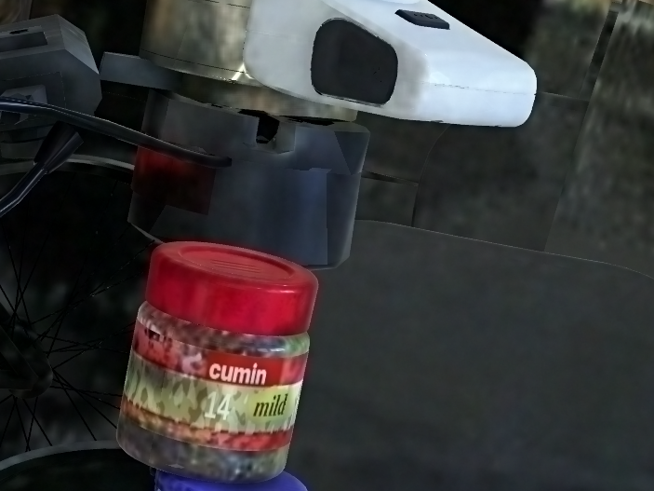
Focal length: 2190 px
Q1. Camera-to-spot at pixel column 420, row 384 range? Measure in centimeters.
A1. Around 153 centimetres.

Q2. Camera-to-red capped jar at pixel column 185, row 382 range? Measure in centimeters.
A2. Around 55 centimetres.

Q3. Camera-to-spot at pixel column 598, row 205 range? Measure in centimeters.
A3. Around 216 centimetres.

